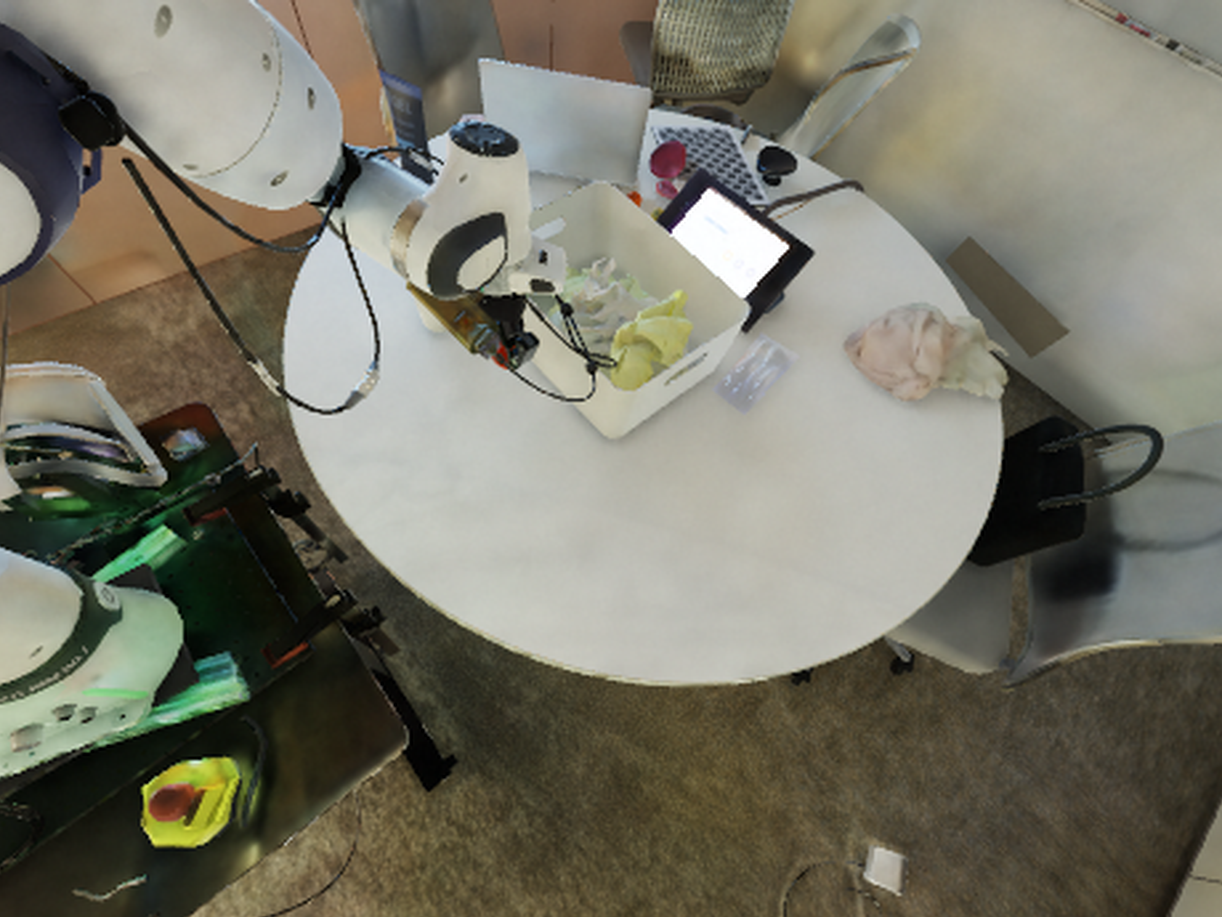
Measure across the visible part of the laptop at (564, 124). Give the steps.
Real span ≈ 32.1 cm
Edges: (483, 110), (642, 138)
Apparent span = √((642 - 483)² + (138 - 110)²) = 161 px
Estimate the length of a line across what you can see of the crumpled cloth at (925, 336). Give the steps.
Real span ≈ 18.2 cm
Edges: (924, 303), (927, 394)
Apparent span = √((927 - 924)² + (394 - 303)²) = 91 px
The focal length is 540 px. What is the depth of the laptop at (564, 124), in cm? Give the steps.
Distance from the camera = focal length × real span / apparent span = 540 × 32.1 / 161 = 107.7 cm
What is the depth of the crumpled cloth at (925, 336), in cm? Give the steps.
Distance from the camera = focal length × real span / apparent span = 540 × 18.2 / 91 = 108.0 cm
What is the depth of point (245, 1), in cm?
28.8
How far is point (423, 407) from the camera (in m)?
0.901
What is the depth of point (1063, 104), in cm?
163.3
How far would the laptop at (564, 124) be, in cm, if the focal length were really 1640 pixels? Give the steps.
Distance from the camera = focal length × real span / apparent span = 1640 × 32.1 / 161 = 327.0 cm
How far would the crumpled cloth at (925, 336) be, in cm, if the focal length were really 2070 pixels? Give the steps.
Distance from the camera = focal length × real span / apparent span = 2070 × 18.2 / 91 = 414.0 cm
